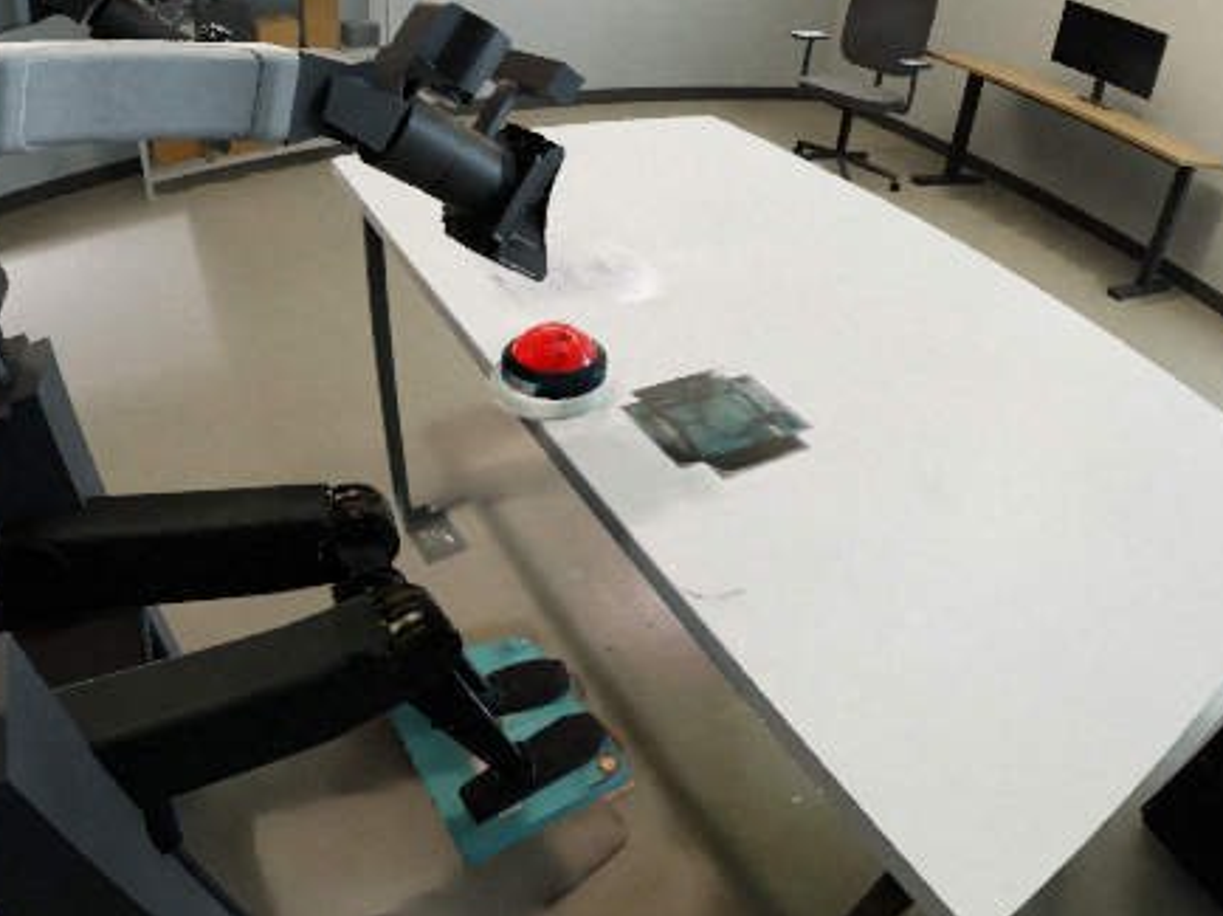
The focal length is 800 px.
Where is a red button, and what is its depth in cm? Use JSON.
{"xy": [550, 362], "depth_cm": 71.1}
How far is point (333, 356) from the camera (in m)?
2.084
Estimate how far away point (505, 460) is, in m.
1.826
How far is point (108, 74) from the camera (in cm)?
29.7
